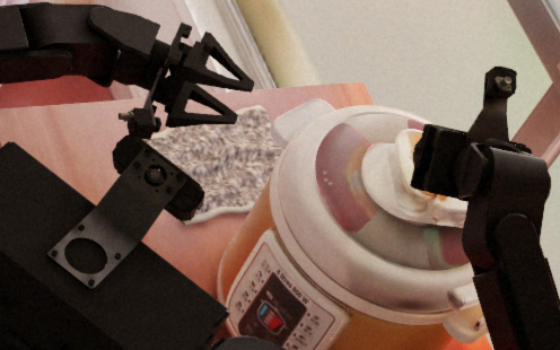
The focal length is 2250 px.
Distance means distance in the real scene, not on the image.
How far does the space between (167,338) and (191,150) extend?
0.743m

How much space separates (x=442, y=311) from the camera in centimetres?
243.1

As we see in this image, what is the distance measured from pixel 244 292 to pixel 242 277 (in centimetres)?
1.8

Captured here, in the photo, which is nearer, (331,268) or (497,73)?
(497,73)

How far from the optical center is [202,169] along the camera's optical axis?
8.875ft

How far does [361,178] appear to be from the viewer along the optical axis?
2.438 metres

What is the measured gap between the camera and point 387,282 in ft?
7.831

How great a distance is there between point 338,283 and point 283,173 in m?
0.142

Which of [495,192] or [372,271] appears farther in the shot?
[372,271]

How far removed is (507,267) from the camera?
213.8 centimetres

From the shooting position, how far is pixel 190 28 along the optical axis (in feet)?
8.199

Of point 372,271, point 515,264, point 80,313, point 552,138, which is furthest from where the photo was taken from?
point 552,138

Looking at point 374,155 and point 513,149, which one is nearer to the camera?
point 513,149

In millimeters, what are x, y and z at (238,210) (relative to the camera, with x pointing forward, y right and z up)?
(2695, -49, -43)

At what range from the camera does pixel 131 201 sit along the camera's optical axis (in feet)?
6.720

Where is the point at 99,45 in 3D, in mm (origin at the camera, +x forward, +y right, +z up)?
(2472, -198, 142)

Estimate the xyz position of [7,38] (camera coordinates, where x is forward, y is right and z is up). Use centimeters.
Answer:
(243.8, -29.6, 14.8)

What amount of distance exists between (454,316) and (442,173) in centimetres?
24.1

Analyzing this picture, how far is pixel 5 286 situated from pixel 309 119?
0.620 m

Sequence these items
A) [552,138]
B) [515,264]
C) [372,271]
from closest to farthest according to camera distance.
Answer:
[515,264] → [372,271] → [552,138]

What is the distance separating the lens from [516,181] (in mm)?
2162

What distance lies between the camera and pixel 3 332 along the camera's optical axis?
2.053 m

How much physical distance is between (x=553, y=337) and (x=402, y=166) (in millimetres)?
343
